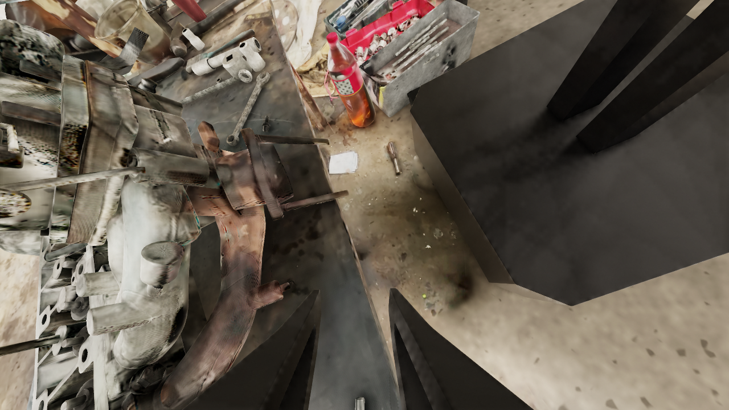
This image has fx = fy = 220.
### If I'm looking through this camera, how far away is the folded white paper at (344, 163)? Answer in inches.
About 35 inches.

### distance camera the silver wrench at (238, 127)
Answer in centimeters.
Around 35 centimeters.

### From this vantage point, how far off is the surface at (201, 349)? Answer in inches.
7 inches from the camera.

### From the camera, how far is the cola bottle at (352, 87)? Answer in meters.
About 0.74 meters.

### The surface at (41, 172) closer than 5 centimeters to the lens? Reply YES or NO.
NO.

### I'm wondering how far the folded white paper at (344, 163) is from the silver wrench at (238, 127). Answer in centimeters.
That's roughly 54 centimeters.

